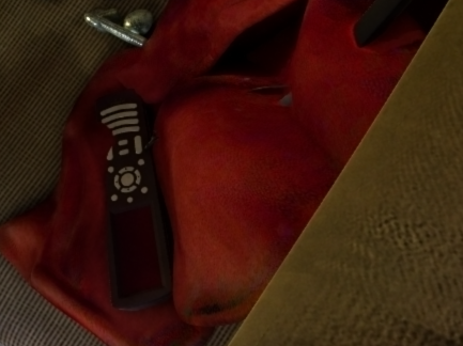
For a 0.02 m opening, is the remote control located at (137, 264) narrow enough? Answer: no
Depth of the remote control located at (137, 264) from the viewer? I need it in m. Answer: 1.21 m
